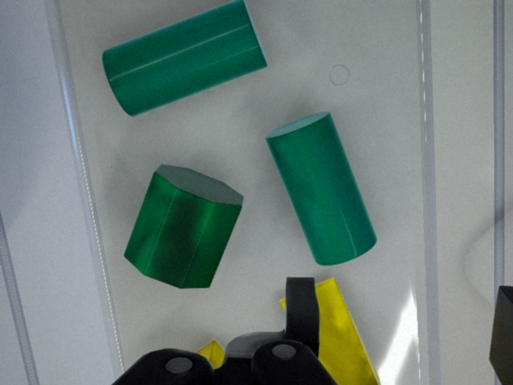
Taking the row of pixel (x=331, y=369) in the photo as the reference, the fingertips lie above it.
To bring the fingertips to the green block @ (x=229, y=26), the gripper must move 5 cm to the left, 7 cm up and 11 cm forward.
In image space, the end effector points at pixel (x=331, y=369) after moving down.
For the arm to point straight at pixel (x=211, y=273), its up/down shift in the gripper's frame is 3 cm down.
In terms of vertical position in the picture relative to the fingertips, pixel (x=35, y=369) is further down.
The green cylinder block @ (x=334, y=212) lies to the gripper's left.
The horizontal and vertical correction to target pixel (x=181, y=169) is 8 cm to the left and 1 cm up.
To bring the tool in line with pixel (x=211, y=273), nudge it left.
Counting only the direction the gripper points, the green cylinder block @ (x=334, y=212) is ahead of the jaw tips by 11 cm.
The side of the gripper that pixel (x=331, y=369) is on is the left.
